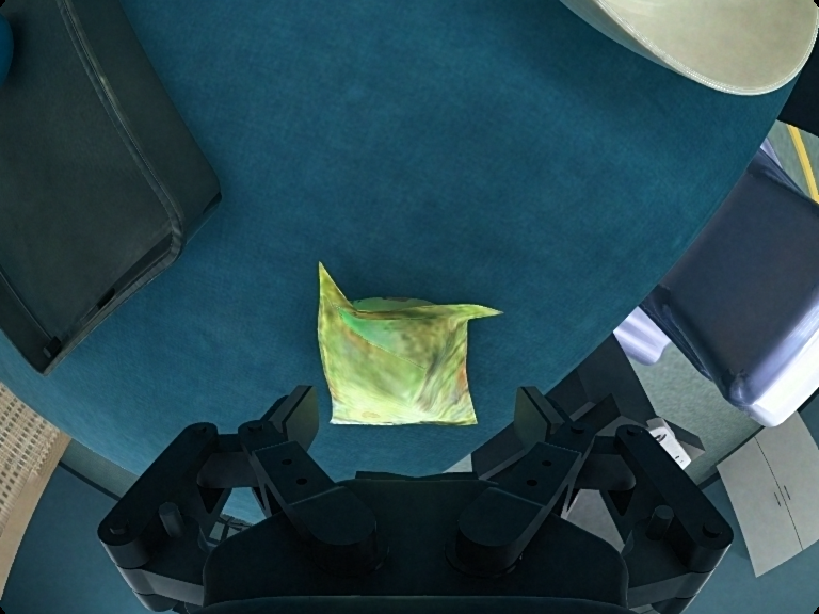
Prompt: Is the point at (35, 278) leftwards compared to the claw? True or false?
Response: true

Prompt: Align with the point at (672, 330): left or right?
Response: right

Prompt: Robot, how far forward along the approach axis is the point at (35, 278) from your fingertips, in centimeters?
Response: ~1.6 centimeters

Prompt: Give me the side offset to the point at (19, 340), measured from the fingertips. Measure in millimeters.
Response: left by 344 millimeters

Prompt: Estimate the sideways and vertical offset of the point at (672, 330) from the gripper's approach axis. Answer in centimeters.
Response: right by 29.7 centimeters; down by 1.4 centimeters

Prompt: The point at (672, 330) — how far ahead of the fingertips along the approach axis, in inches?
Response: ~7.1 inches

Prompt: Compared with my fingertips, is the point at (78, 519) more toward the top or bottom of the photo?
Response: bottom

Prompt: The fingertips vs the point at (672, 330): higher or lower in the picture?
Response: lower

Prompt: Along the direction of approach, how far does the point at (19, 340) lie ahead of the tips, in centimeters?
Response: ~1.3 centimeters

